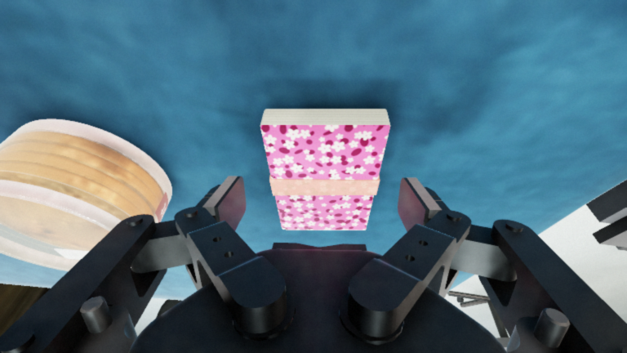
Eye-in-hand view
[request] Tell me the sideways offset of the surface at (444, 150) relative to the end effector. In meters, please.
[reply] Right 0.068 m
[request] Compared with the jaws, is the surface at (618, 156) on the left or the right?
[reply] Right
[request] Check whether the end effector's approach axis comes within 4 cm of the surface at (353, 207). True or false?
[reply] True
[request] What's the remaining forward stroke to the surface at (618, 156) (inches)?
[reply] Approximately 0.3 in
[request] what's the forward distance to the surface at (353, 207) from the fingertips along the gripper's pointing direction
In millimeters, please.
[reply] Approximately 8 mm
